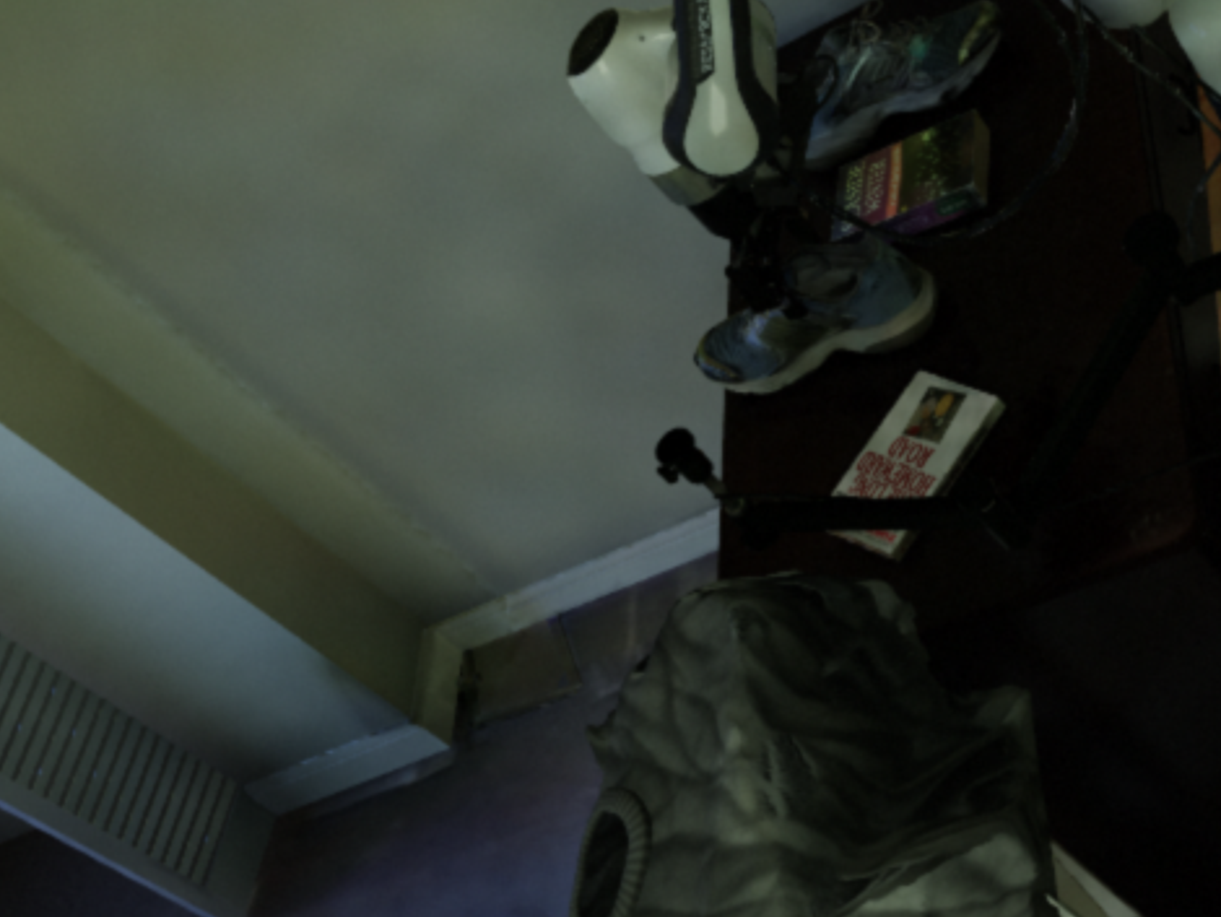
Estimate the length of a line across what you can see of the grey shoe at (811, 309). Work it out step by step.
Real size ≈ 10.9 cm
Edges: (792, 252), (827, 355)
Size in pixels = √((827 - 792)² + (355 - 252)²) = 109 px
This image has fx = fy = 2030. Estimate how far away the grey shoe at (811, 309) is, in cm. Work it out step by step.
Depth = focal length × real size / size in pixels = 2030 × 10.9 / 109 = 203.0 cm
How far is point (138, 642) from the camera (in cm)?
313.8
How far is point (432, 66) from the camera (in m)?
2.495
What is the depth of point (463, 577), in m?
3.305
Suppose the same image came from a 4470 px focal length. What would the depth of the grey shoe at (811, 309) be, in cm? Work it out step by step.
Depth = focal length × real size / size in pixels = 4470 × 10.9 / 109 = 447.0 cm
